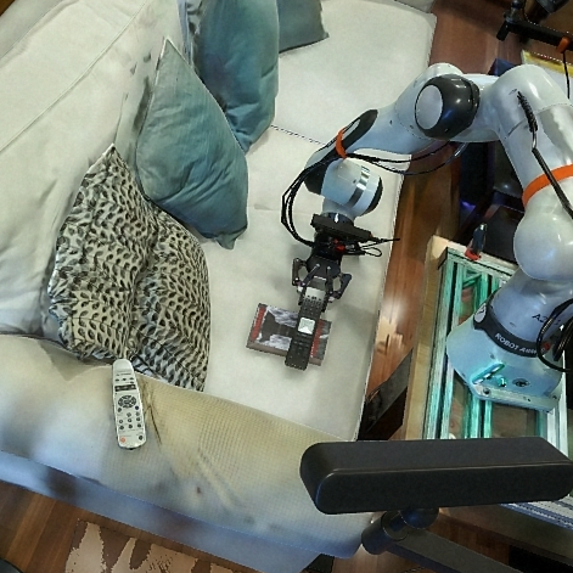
Question: For this image, is the camera closer to the blue pillow near (228, 52) or not, when compared with the patterned pillow near (161, 279)? Answer yes or no.
Answer: No.

Question: Can you tell me whether the silver remote near (134, 422) or the teal pillow near (212, 184) is closer to the camera?
Answer: It's the silver remote.

Question: Distance, the teal pillow near (212, 184) to the dark remote near (307, 326)? Roughly is fine.
Answer: Close to 0.4 m.

Question: Do you think the spot at (177, 389) or the spot at (95, 4) is closer to the camera?
Answer: The spot at (177, 389), by the look of it.

Question: Distance of the patterned pillow near (161, 279) relative to the blue pillow near (228, 52)? Roughly is fine.
Answer: Approximately 0.7 m.

Question: Quick one: depth of the dark remote near (307, 326)? Roughly is fine.
Answer: Maybe 1.4 m.

